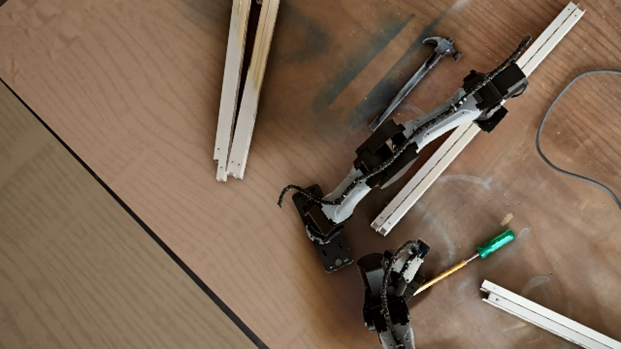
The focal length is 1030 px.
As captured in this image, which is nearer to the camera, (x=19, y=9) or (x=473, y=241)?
(x=473, y=241)

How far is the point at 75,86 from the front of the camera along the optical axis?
2491 mm

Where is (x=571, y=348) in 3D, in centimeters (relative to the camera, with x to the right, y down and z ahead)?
(58.5, 39.1, 231.3)

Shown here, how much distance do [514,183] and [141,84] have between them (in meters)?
0.92

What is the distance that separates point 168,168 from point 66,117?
28.0 centimetres

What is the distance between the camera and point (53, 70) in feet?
8.21

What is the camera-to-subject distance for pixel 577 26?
2445 millimetres

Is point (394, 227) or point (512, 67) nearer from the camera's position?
point (512, 67)

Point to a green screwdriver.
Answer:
(483, 249)

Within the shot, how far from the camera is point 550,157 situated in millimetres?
2393

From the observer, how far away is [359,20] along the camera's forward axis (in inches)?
97.61

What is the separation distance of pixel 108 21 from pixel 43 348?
2.614 ft

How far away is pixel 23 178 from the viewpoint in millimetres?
2457

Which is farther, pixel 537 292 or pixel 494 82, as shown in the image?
pixel 537 292

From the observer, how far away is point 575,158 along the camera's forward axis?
2389 millimetres

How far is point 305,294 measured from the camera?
7.774 feet

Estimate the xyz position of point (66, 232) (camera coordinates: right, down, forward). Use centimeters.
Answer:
(-57.5, 13.6, 242.8)

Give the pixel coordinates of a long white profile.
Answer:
[585,339]

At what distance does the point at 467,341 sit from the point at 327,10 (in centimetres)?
85.1

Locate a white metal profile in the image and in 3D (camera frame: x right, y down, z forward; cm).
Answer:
(491, 286), at (40.5, 25.1, 230.5)
